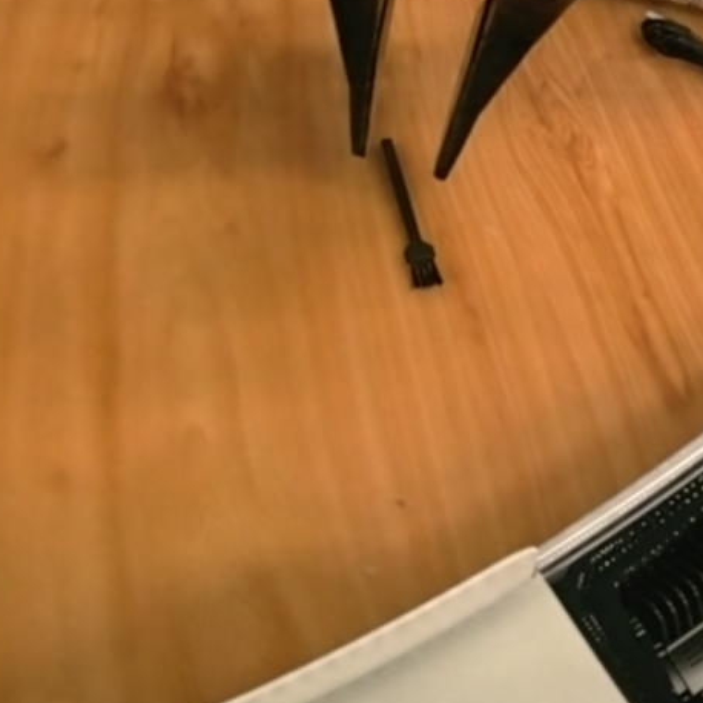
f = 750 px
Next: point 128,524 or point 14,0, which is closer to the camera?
point 128,524
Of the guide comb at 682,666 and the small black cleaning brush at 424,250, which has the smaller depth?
the guide comb
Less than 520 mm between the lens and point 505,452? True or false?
true
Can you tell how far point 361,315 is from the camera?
299 mm
